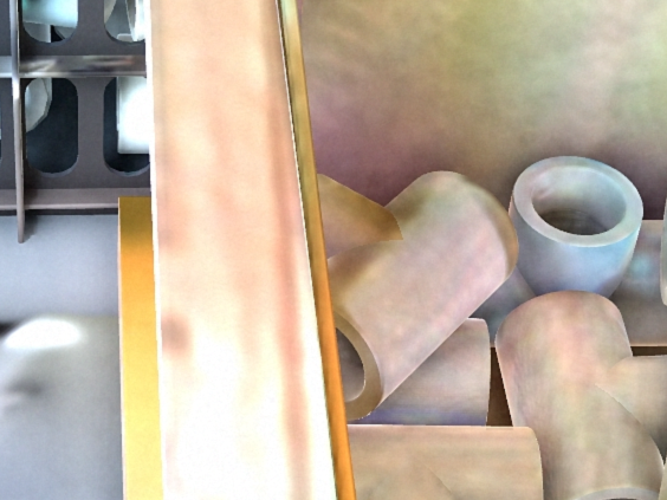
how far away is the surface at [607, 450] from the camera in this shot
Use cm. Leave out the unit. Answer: 47.9
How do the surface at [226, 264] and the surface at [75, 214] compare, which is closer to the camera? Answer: surface at [226, 264]
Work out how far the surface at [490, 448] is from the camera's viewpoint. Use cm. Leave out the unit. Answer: 47.7
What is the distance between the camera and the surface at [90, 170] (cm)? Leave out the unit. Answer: 55.8
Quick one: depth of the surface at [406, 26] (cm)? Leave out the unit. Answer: 49.0
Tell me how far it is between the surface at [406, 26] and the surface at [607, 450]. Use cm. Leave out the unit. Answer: 11.2
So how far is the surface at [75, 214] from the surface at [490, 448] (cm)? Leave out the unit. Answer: 15.4
